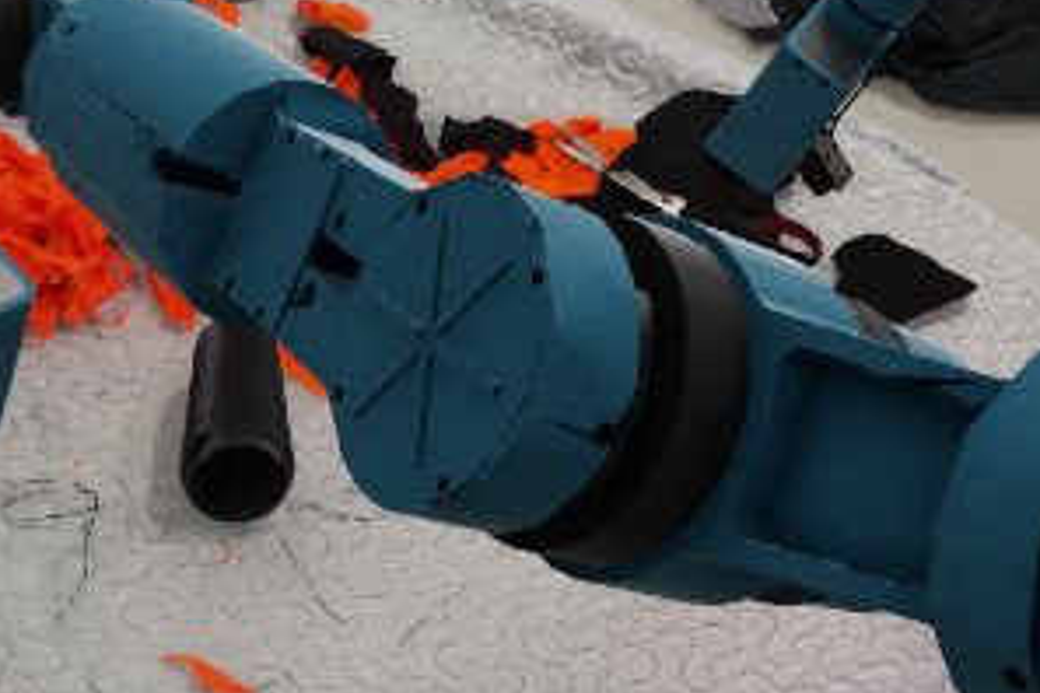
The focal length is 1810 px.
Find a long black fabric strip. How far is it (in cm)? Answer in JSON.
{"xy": [397, 99], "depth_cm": 114.2}
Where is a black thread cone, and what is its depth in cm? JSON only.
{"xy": [246, 432], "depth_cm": 86.5}
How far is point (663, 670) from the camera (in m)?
0.88
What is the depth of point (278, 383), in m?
0.91
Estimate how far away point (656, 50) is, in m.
1.28
